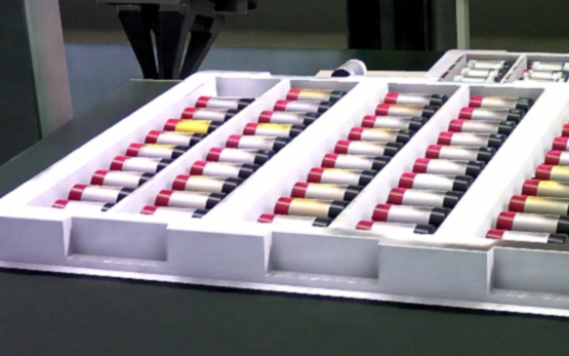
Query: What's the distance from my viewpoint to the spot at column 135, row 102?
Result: Maybe 99.2 centimeters.
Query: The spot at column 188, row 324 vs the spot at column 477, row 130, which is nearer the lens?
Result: Should be the spot at column 188, row 324.
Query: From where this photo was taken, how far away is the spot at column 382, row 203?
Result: Roughly 74.3 centimeters from the viewpoint.
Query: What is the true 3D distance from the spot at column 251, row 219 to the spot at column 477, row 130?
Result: Estimated: 16.2 centimeters.
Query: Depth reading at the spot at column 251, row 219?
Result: Depth: 71.8 centimeters.
